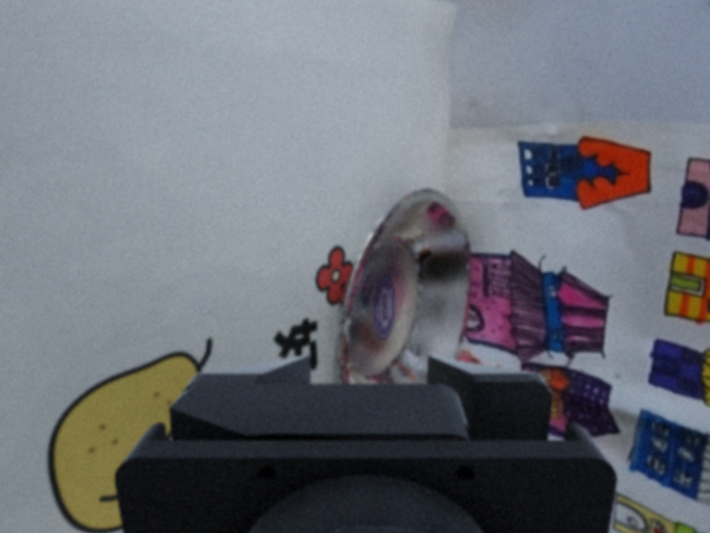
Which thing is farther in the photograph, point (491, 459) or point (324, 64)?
point (324, 64)

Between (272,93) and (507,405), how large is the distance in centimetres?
15.9

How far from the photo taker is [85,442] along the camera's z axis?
169 mm

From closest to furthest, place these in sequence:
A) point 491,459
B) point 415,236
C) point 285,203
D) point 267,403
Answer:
1. point 491,459
2. point 267,403
3. point 285,203
4. point 415,236

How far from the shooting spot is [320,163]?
0.794 ft

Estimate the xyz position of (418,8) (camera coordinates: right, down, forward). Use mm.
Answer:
(38, -153, 289)

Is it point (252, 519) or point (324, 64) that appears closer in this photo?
point (252, 519)

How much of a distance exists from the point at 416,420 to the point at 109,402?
12.1cm

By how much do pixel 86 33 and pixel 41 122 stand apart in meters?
0.03

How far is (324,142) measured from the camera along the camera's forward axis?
9.51 inches

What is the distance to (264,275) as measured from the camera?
0.22m

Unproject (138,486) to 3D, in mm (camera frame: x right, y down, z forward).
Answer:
(-44, 45, 100)

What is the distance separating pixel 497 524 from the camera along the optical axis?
10.0 centimetres

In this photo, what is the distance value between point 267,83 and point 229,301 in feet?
0.31

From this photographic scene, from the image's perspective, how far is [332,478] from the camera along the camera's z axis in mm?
98

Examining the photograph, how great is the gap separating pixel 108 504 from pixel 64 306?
3.03 inches

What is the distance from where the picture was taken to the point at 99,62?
0.15 meters

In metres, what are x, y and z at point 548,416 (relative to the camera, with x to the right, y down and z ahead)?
(0.051, 0.039, 0.125)

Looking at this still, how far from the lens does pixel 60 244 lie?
154mm

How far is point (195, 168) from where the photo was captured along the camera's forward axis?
187 mm

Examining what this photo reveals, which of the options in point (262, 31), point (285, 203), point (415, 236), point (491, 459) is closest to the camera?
point (491, 459)

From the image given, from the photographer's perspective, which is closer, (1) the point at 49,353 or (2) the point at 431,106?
(1) the point at 49,353

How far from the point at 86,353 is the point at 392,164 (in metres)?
0.19
